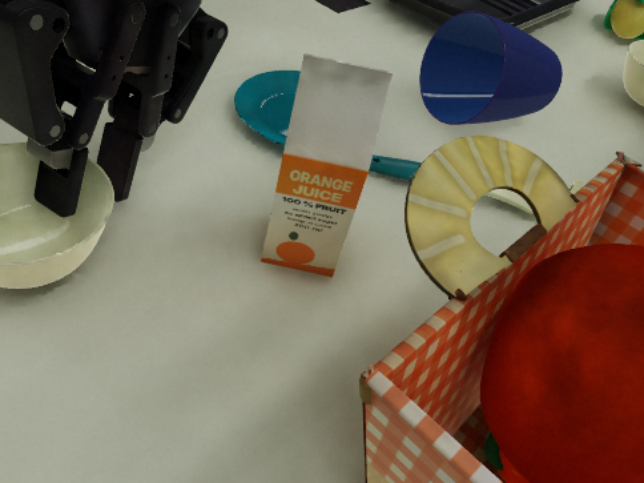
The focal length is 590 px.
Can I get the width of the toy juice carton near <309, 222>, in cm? 3.8 centimetres
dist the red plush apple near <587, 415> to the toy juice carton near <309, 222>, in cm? 14.9 centimetres
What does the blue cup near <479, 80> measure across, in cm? 6.9 centimetres
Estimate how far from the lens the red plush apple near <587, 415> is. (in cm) 16.6 centimetres
